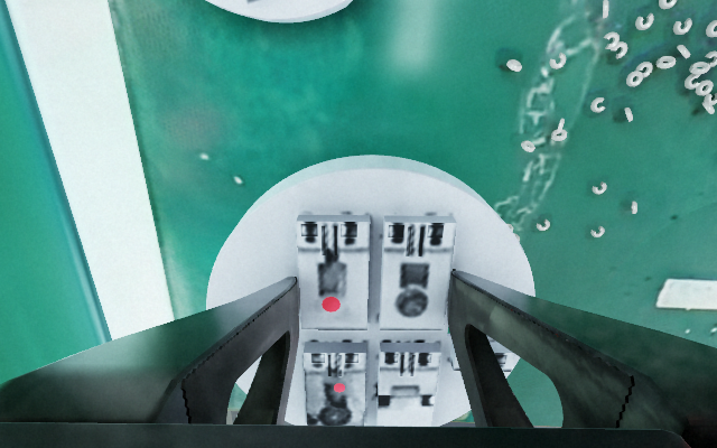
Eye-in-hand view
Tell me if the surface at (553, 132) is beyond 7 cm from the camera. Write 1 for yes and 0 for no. 1
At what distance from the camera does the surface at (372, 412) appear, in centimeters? Around 13.3 cm.
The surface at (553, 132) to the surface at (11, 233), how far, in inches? Around 10.5 in.
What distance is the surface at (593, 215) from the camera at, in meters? Around 0.177 m.
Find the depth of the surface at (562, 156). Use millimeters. Around 164 mm.
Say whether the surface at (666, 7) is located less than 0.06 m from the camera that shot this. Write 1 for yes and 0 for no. 0
